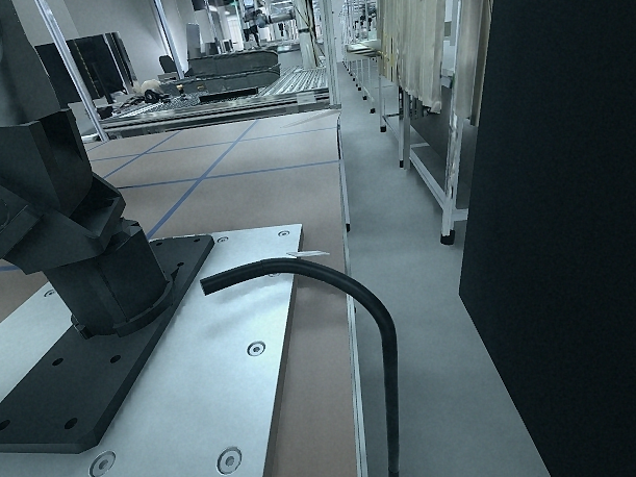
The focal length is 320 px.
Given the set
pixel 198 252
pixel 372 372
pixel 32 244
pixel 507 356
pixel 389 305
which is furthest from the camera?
pixel 389 305

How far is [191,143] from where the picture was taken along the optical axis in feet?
2.725

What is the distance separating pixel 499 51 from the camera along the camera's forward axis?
2.762 ft

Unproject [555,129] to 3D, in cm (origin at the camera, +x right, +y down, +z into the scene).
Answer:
(47.4, -21.7, 65.3)

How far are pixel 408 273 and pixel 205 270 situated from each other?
52.82 inches

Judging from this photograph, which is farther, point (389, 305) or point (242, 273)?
point (389, 305)

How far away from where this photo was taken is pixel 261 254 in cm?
30.2

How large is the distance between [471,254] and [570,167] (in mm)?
593

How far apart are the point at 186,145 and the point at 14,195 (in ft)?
2.354

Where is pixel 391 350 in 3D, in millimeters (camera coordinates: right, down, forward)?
(58, 89, 257)

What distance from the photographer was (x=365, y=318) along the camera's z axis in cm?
131.6

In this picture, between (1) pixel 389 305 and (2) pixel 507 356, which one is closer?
(2) pixel 507 356

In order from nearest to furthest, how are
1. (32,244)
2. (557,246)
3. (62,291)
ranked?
1. (32,244)
2. (62,291)
3. (557,246)

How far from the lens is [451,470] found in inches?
32.66

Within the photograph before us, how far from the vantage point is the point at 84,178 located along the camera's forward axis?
21.1cm

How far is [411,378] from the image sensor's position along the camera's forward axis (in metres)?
1.062

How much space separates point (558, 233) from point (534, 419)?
510mm

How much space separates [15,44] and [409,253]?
1.623 metres

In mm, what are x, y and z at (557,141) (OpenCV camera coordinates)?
(476, -193, 650)

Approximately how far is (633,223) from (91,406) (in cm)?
69.1

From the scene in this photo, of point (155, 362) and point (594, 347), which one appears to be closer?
point (155, 362)

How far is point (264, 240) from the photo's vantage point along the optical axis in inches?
12.78

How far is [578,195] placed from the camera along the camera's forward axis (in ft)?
1.989
